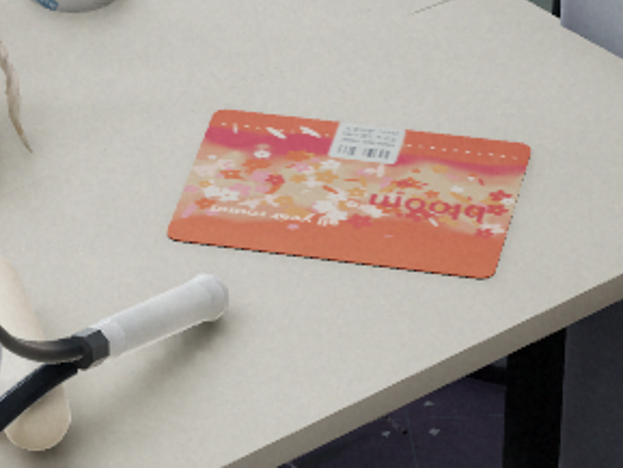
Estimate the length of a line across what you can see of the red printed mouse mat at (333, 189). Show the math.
Physical size ≈ 26.6 cm
Edges: (190, 172), (512, 212)
Size in pixels = √((512 − 190)² + (212 − 172)²) = 324 px
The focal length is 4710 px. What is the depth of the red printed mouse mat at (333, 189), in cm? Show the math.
Depth = focal length × physical size ÷ size in pixels = 4710 × 26.6 ÷ 324 = 386.7 cm
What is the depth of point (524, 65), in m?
4.012
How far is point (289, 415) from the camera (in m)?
3.564
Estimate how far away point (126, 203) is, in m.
3.826
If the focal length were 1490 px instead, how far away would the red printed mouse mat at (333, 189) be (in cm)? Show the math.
Depth = focal length × physical size ÷ size in pixels = 1490 × 26.6 ÷ 324 = 122.3 cm
